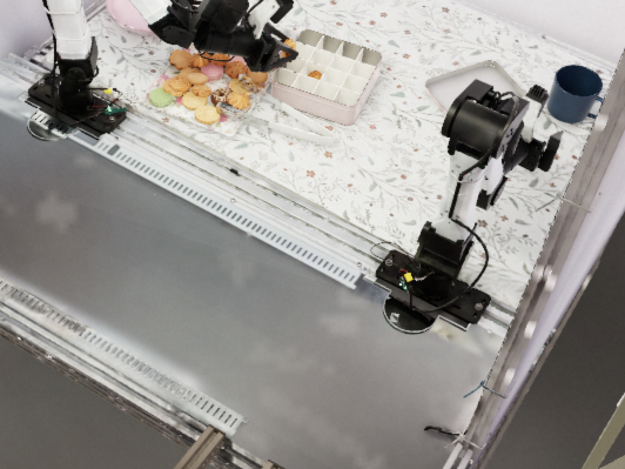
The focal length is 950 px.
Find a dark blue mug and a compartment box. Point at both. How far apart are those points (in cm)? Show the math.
Dark blue mug: pixel (565, 99), depth ≈ 192.7 cm
Compartment box: pixel (354, 64), depth ≈ 196.2 cm
Difference across the image ≈ 43.3 cm
Depth difference = 196.2 − 192.7 = 3.5 cm
Distance = √(difference across the image² + depth difference²) = √(43.3² + 3.5²) = 43.4 cm
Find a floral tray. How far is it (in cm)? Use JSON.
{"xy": [175, 109], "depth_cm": 191.2}
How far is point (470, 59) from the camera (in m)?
2.077
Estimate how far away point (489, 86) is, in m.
1.446
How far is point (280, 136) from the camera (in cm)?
189.4
